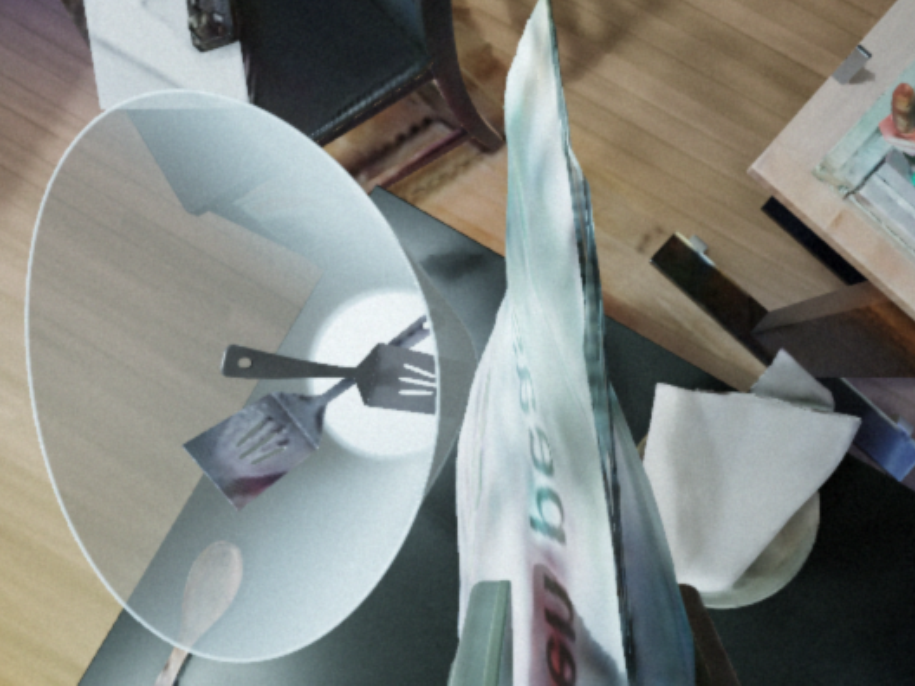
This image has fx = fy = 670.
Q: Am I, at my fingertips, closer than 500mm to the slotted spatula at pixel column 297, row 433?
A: Yes
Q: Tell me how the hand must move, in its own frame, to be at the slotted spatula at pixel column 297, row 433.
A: Left: 191mm, down: 67mm, forward: 369mm
